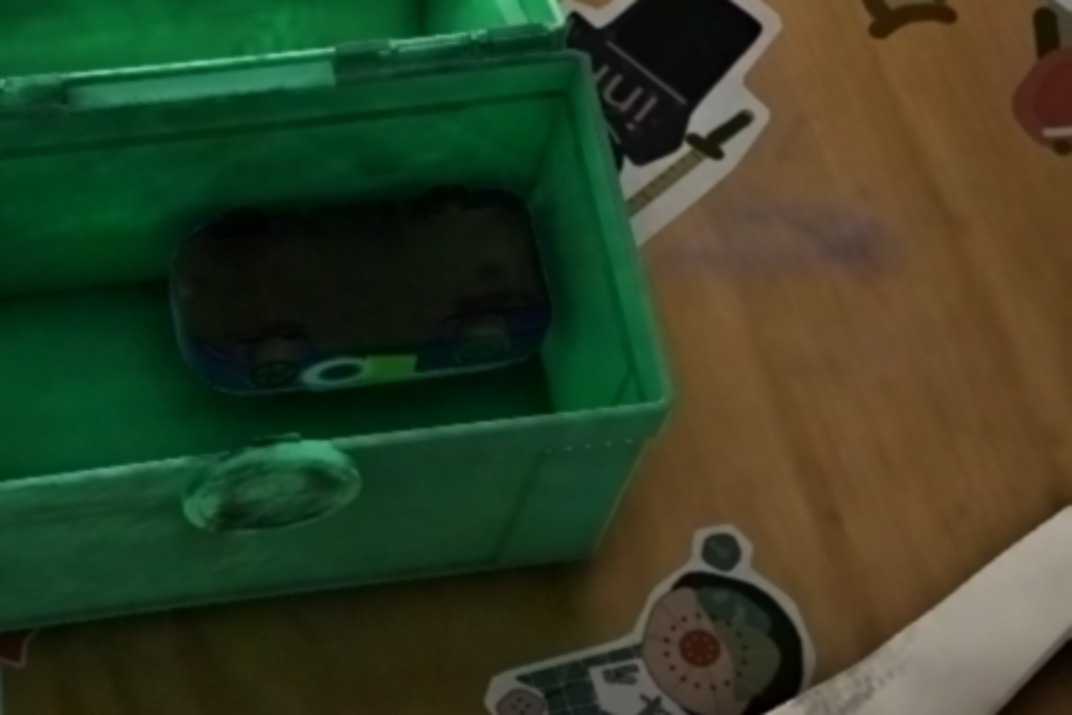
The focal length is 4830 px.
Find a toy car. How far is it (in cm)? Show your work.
Location: (280, 303)
Edge pixels: (172, 311), (545, 269)
Size in the image = √((545 - 172)² + (311 - 269)²) = 375 px
Actual size ≈ 6.9 cm
Depth = focal length × actual size / size in the image = 4830 × 6.9 / 375 = 88.9 cm
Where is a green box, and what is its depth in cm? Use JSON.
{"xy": [101, 473], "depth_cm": 80.8}
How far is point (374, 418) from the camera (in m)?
0.88
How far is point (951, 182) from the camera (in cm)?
92.1
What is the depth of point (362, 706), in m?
0.85
